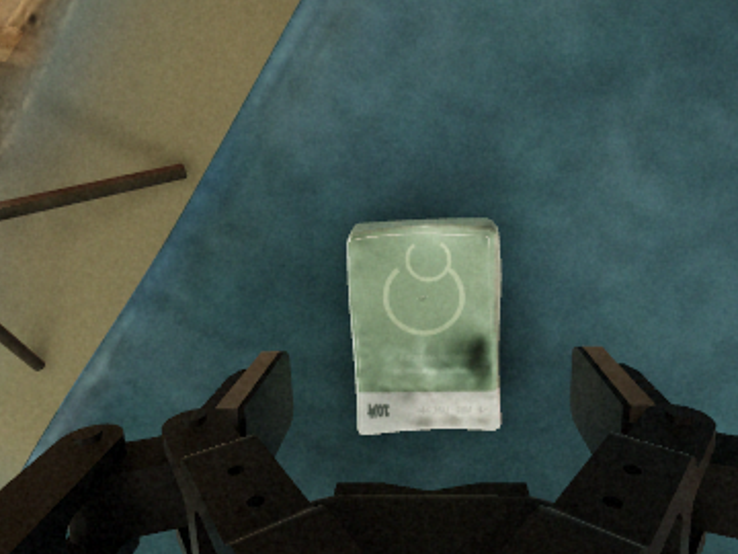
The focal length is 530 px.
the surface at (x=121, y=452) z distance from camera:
10.4 cm
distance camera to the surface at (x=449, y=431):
21.7 cm
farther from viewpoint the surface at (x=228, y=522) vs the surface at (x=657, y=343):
the surface at (x=657, y=343)
